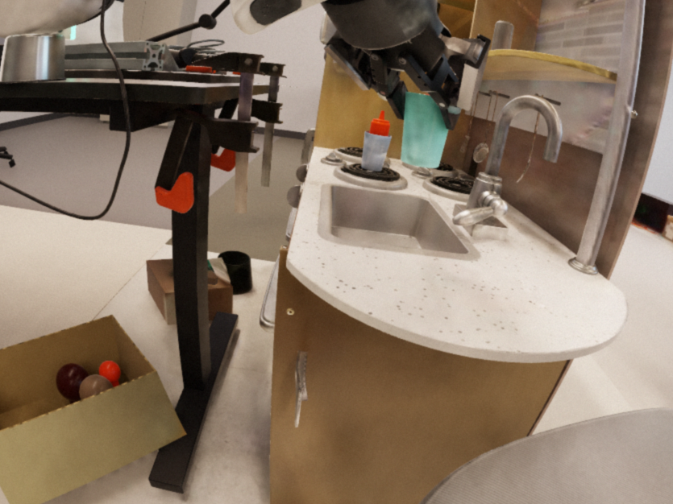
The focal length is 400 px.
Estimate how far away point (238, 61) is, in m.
0.477
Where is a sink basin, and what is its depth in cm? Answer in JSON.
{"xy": [338, 223], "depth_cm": 63.7}
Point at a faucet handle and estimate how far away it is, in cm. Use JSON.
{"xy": [489, 208], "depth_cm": 48.2}
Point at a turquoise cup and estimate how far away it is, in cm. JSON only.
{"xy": [417, 117], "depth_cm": 34.4}
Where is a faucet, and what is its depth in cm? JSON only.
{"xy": [514, 105], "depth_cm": 47.0}
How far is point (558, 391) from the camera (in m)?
1.036
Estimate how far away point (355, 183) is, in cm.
65.0
